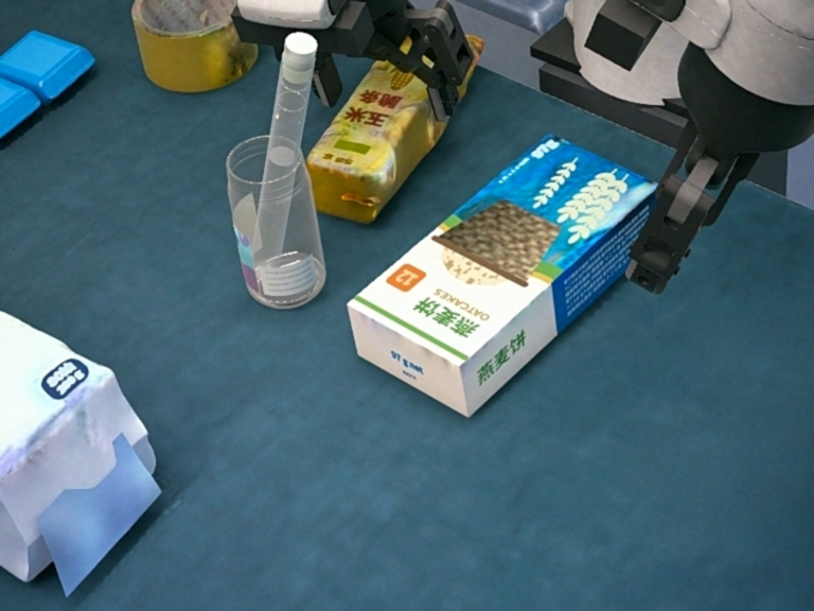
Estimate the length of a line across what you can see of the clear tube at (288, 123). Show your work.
Real span: about 2.0 cm
Endpoints: (272, 120), (304, 126)
Span in pixels = sqrt((304 - 272)^2 + (126 - 120)^2) = 33 px
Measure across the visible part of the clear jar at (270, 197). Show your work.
Real span: about 11.9 cm
Endpoints: (260, 136), (289, 308)
Span in pixels = sqrt((289 - 260)^2 + (308 - 136)^2) = 174 px
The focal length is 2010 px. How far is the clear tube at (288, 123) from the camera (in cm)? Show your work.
Depth = focal length * real span / span in pixels = 2010 * 2.0 / 33 = 121.8 cm
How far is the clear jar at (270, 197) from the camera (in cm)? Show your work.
Depth = focal length * real span / span in pixels = 2010 * 11.9 / 174 = 137.5 cm
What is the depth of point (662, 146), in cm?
145.9
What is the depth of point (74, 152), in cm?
152.1
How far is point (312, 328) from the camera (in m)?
1.356
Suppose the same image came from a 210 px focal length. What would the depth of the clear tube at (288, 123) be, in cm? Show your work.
Depth = focal length * real span / span in pixels = 210 * 2.0 / 33 = 12.7 cm
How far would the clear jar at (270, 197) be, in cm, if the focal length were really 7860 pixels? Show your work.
Depth = focal length * real span / span in pixels = 7860 * 11.9 / 174 = 537.6 cm
